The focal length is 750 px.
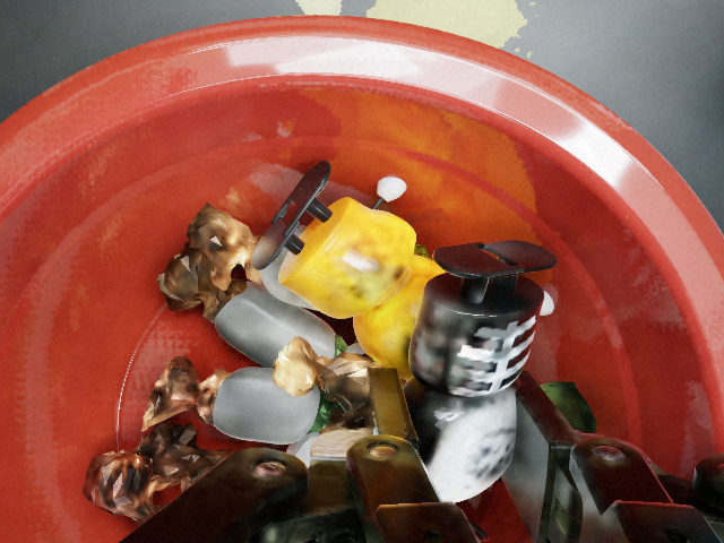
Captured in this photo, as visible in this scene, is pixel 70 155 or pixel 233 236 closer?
pixel 70 155

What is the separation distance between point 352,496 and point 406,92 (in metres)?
0.071

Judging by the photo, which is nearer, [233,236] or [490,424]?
[490,424]

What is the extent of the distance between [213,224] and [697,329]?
0.102m

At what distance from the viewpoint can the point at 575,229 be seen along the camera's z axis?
0.148 metres

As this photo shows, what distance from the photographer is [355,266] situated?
15.5 centimetres

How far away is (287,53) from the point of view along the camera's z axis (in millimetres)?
137

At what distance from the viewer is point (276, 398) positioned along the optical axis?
17.3 centimetres

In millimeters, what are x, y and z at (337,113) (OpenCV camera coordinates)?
(-5, -31, 146)

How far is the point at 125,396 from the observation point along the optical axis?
7.26 inches

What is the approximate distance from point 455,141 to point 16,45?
114 millimetres

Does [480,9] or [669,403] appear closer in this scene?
[669,403]

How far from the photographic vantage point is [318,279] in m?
0.155

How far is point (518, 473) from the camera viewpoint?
15.1 cm

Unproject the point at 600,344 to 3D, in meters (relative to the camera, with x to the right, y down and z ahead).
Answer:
(0.049, 0.015, 0.157)

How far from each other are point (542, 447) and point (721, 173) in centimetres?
9.6

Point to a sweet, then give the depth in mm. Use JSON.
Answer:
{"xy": [256, 394], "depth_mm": 173}

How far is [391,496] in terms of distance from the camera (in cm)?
10.9
